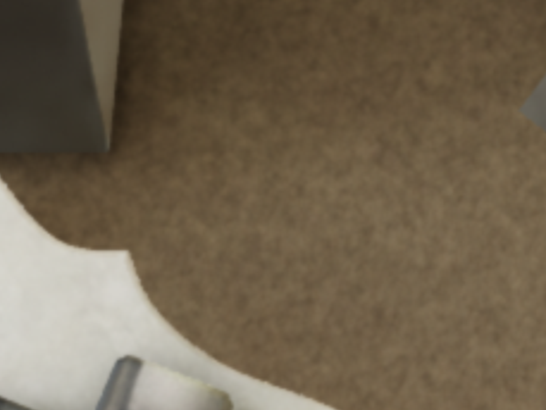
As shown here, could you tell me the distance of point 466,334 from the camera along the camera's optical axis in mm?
1715

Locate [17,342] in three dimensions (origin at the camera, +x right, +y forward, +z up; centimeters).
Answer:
(-9.8, 113.6, -5.3)

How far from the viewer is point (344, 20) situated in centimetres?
177.0

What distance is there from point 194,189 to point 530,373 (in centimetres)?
22.4

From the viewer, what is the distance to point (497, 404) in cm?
170.4

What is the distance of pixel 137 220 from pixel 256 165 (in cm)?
7.7

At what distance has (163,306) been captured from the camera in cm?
172.9

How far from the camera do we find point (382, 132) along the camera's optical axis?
1.751m

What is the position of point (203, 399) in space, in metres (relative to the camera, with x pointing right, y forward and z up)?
(-0.026, 1.100, -0.072)

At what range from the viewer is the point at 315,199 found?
5.714ft

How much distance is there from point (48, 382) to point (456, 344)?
2.015 feet

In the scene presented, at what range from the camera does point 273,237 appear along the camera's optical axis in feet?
5.698

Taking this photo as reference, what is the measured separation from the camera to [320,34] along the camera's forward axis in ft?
5.803

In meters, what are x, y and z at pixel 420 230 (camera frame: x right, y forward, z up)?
(0.086, 1.734, -0.015)

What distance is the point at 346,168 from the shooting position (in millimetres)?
1746
